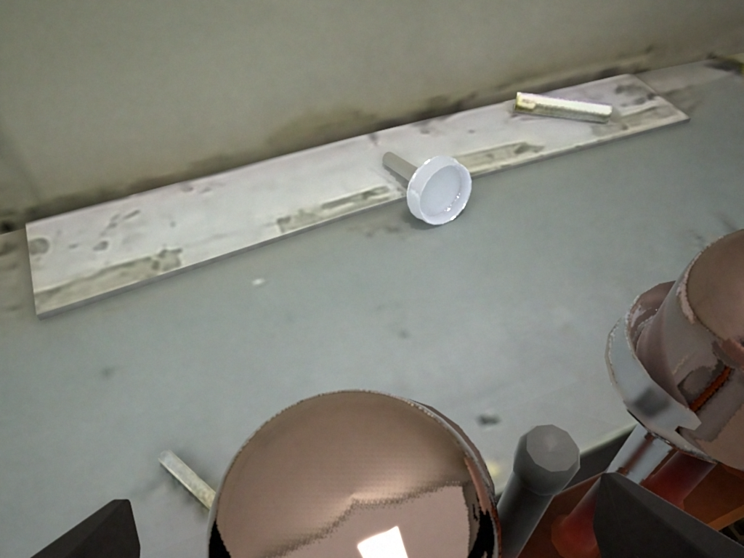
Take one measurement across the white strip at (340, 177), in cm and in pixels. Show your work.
Physical size ≈ 59.9 cm
Edge pixels: (31, 272), (645, 84)
Size in the image = √((645 - 31)² + (272 - 84)²) = 642 px
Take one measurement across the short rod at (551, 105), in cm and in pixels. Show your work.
Physical size ≈ 9.1 cm
Edge pixels: (515, 101), (611, 113)
Size in the image = √((611 - 515)² + (113 - 101)²) = 97 px
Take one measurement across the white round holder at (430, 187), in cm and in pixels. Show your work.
Physical size ≈ 4.7 cm
Edge pixels: (423, 220), (427, 159)
Size in the image = √((427 - 423)² + (220 - 159)²) = 61 px
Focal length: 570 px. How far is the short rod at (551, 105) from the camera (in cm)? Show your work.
Distance = focal length · physical size / size in the image = 570 · 9.1 / 97 = 53.5 cm
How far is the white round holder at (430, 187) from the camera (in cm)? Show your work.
Distance = focal length · physical size / size in the image = 570 · 4.7 / 61 = 43.9 cm
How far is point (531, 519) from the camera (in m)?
0.18
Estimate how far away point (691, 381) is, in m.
0.14
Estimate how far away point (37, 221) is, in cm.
45.8
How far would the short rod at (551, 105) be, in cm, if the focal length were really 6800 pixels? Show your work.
Distance = focal length · physical size / size in the image = 6800 · 9.1 / 97 = 637.9 cm
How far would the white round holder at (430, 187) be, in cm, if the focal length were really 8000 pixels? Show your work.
Distance = focal length · physical size / size in the image = 8000 · 4.7 / 61 = 616.4 cm
